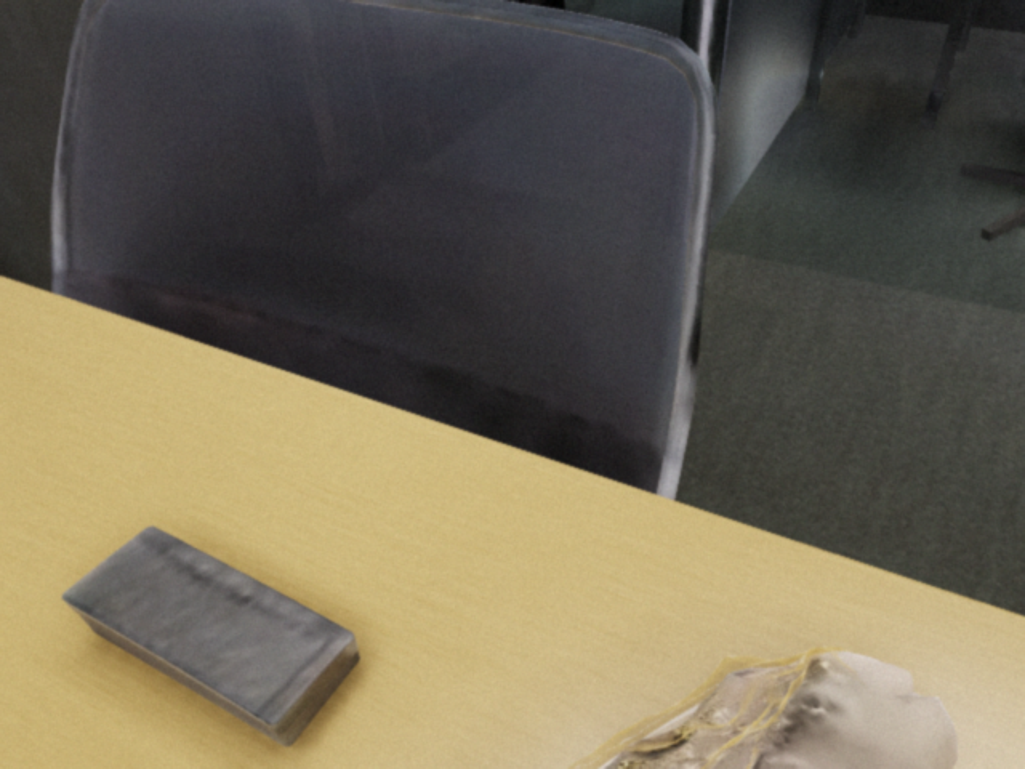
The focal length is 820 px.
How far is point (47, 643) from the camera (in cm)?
37.8
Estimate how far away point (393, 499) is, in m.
0.424
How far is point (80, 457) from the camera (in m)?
0.462
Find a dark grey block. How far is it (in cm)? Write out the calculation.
Pixel: (172, 580)
Endpoints: (103, 560), (330, 696)
Apparent span = √((330 − 103)² + (696 − 560)²) = 265 px
True span ≈ 11.9 cm
Depth = focal length × true span / apparent span = 820 × 11.9 / 265 = 36.8 cm
